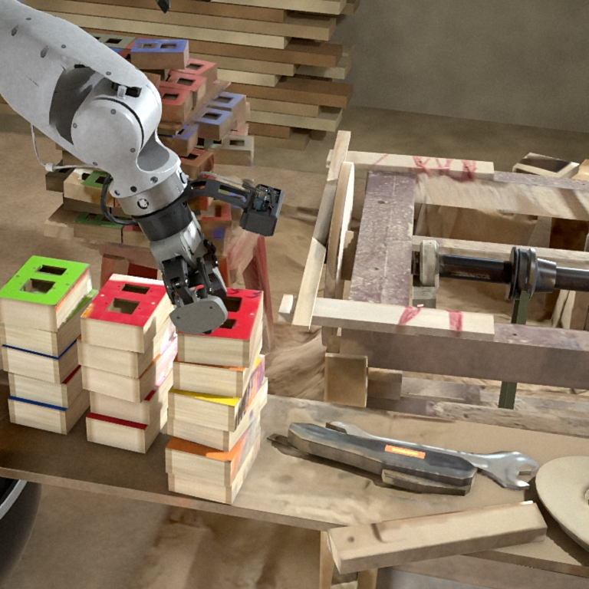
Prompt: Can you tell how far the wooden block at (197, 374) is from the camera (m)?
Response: 1.28 m

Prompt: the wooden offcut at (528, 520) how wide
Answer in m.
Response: 0.05 m

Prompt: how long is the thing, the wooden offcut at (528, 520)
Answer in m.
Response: 0.26 m

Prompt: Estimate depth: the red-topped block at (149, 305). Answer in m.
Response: 1.38 m

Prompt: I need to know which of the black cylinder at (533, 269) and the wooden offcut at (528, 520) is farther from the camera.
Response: The black cylinder

